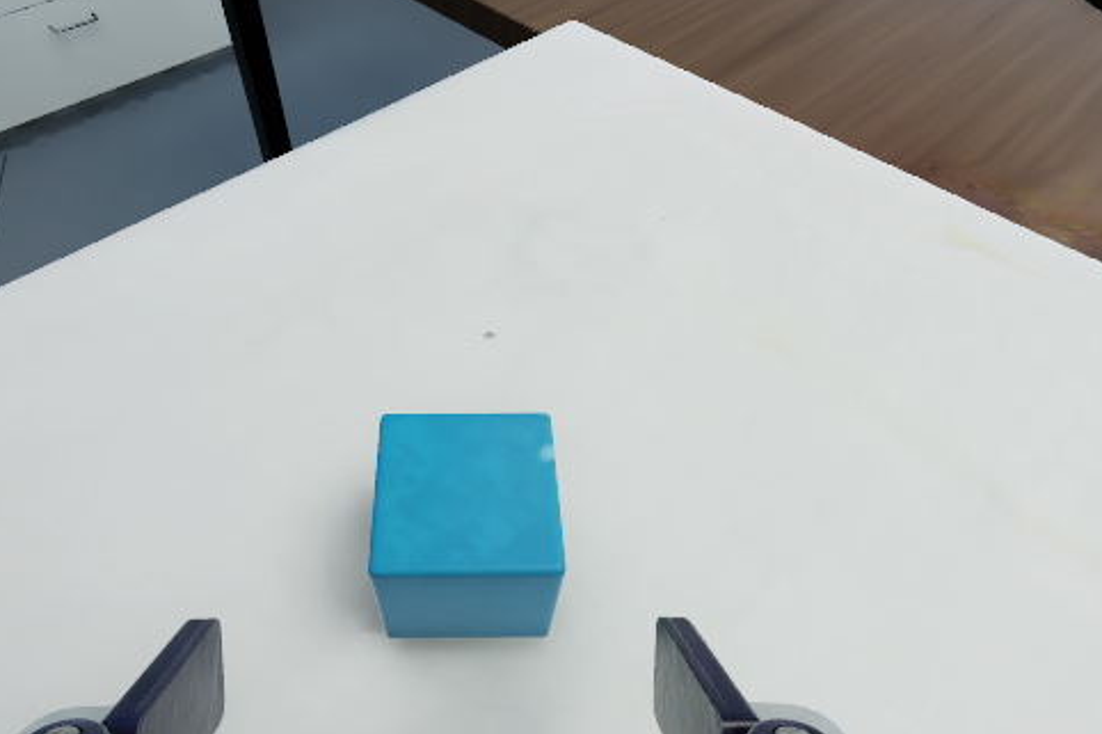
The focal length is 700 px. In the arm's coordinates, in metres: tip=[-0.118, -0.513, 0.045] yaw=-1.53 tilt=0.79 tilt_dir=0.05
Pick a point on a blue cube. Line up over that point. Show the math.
Blue cube: pixel (481, 483)
Where the gripper would land: (447, 704)
Gap right in the image ~ 0.010 m
Gap up in the image ~ 0.045 m
Image right, in the arm's axes = (cos(yaw), sin(yaw)) = (cos(-1.53), sin(-1.53)) = (0.041, -0.999)
Image up, in the arm's axes = (-sin(yaw), cos(yaw)) = (0.999, 0.041)
Move = gap right * image right + gap up * image up = 0.010 * (0.041, -0.999) + 0.045 * (0.999, 0.041) = (0.045, -0.008) m
Target = tip + move = (-0.118, -0.513) + (0.045, -0.008) = (-0.073, -0.521) m
Length of the move = sqrt(0.045**2 + (-0.008)**2) = 0.046 m
Lined up before moving (within 0.02 m)? 0.046 >= 0.02, so no
